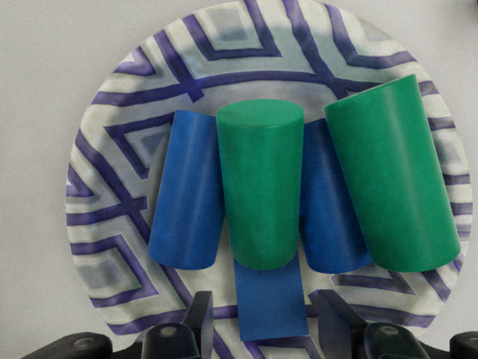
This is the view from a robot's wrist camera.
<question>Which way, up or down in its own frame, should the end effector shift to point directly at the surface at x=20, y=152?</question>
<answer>up</answer>
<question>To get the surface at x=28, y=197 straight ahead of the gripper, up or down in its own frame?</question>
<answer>up</answer>
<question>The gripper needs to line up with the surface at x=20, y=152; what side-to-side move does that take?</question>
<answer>11.4 cm to the left</answer>
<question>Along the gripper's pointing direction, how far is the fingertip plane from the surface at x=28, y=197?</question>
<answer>2.2 cm</answer>
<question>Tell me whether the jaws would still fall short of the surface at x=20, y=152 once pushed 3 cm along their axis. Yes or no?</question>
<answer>no</answer>
